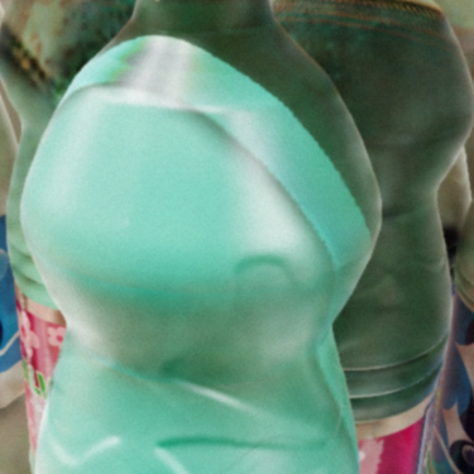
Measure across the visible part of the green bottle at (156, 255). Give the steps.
True size ≈ 6.4 cm
Edges: (30, 255), (371, 255)
Size in pixels = 371 − 30 = 341 px
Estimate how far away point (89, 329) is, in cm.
15.8
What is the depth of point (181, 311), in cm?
14.4
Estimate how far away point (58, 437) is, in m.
0.177
